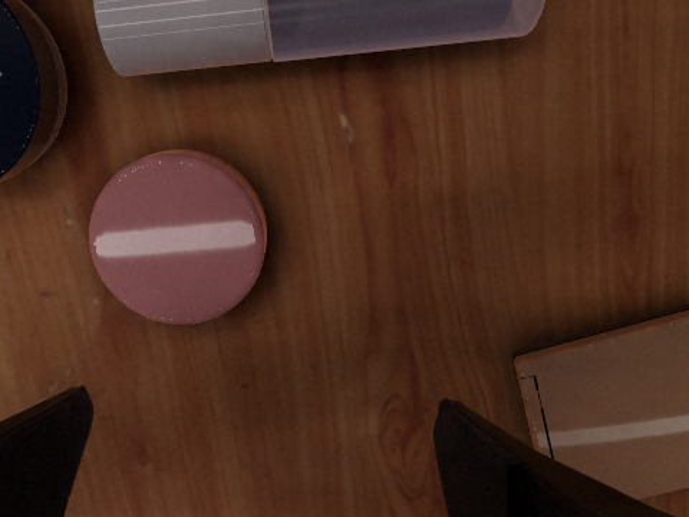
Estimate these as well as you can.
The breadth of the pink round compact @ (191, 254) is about 55 millimetres.
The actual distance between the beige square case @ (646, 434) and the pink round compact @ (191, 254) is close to 169 millimetres.
